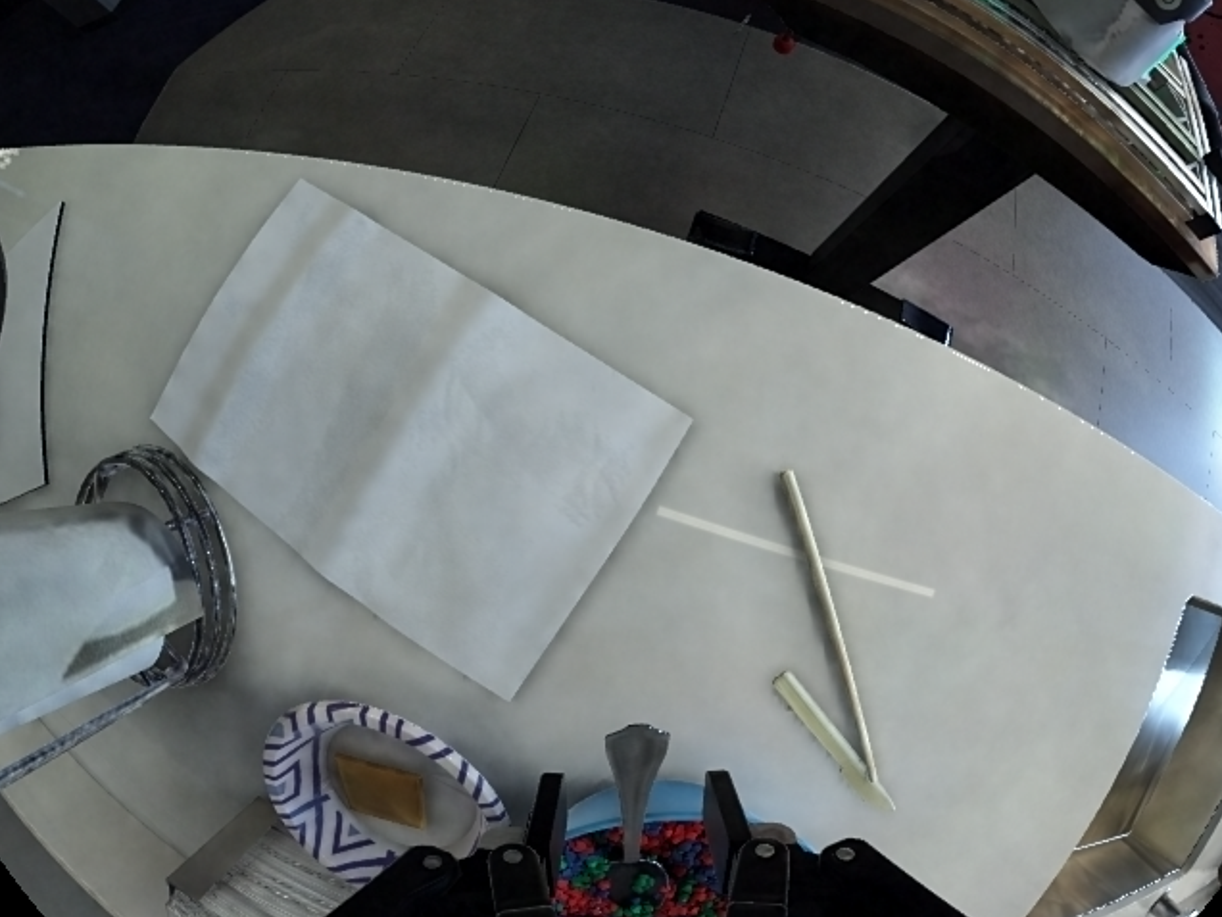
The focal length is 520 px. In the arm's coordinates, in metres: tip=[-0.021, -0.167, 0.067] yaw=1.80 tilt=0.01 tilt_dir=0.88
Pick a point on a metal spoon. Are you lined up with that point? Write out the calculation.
Metal spoon: at (633, 758)
Where the gripper would land: (632, 757)
Gap right in the image ≈ 0.000 m
Gap up in the image ≈ -0.001 m
Image right, in the arm's axes = (cos(yaw), sin(yaw)) = (cos(1.80), sin(1.80)) = (-0.227, 0.974)
Image up, in the arm's axes = (-sin(yaw), cos(yaw)) = (-0.974, -0.227)
Move = gap right · image right + gap up · image up = 0.000 · (-0.227, 0.974) + (-0.001) · (-0.974, -0.227) = (0.001, 0.000) m
Goal = tip + move = (-0.021, -0.167) + (0.001, 0.000) = (-0.020, -0.167) m
Distance to move = √(0.001² + 0.000²) = 0.001 m
Lined up (within 0.02 m)? 0.001 < 0.02, so yes
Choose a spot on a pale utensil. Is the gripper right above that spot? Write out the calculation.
Pale utensil: at (877, 798)
Where the gripper would land: (632, 757)
Gap right in the image ≈ 0.154 m
Gap up in the image ≈ -0.110 m
Image right, in the arm's axes = (cos(yaw), sin(yaw)) = (cos(1.80), sin(1.80)) = (-0.227, 0.974)
Image up, in the arm's axes = (-sin(yaw), cos(yaw)) = (-0.974, -0.227)
Move = gap right · image right + gap up · image up = 0.154 · (-0.227, 0.974) + (-0.110) · (-0.974, -0.227) = (0.072, 0.175) m
Goal = tip + move = (-0.021, -0.167) + (0.072, 0.175) = (0.051, 0.008) m
Distance to move = √(0.072² + 0.175²) = 0.189 m
Lined up (within 0.02 m)? 0.189 ≥ 0.02, so no
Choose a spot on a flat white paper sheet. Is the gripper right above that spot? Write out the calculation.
Flat white paper sheet: at (331, 362)
Where the gripper would land: (632, 757)
Gap right in the image ≈ -0.159 m
Gap up in the image ≈ 0.154 m
Image right, in the arm's axes = (cos(yaw), sin(yaw)) = (cos(1.80), sin(1.80)) = (-0.227, 0.974)
Image up, in the arm's axes = (-sin(yaw), cos(yaw)) = (-0.974, -0.227)
Move = gap right · image right + gap up · image up = -0.159 · (-0.227, 0.974) + 0.154 · (-0.974, -0.227) = (-0.114, -0.190) m
Goal = tip + move = (-0.021, -0.167) + (-0.114, -0.190) = (-0.135, -0.357) m
Distance to move = √((-0.114)² + (-0.190)²) = 0.222 m
Lined up (within 0.02 m)? 0.222 ≥ 0.02, so no
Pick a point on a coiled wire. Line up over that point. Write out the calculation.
Coiled wire: at (98, 473)
Where the gripper would land: (632, 757)
Gap right in the image ≈ -0.341 m
Gap up in the image ≈ 0.088 m
Image right, in the arm's axes = (cos(yaw), sin(yaw)) = (cos(1.80), sin(1.80)) = (-0.227, 0.974)
Image up, in the arm's axes = (-sin(yaw), cos(yaw)) = (-0.974, -0.227)
Move = gap right · image right + gap up · image up = -0.341 · (-0.227, 0.974) + 0.088 · (-0.974, -0.227) = (-0.008, -0.352) m
Goal = tip + move = (-0.021, -0.167) + (-0.008, -0.352) = (-0.029, -0.519) m
Distance to move = √((-0.008)² + (-0.352)²) = 0.352 m
Lined up already (within 0.02 m)? 0.352 ≥ 0.02, so no
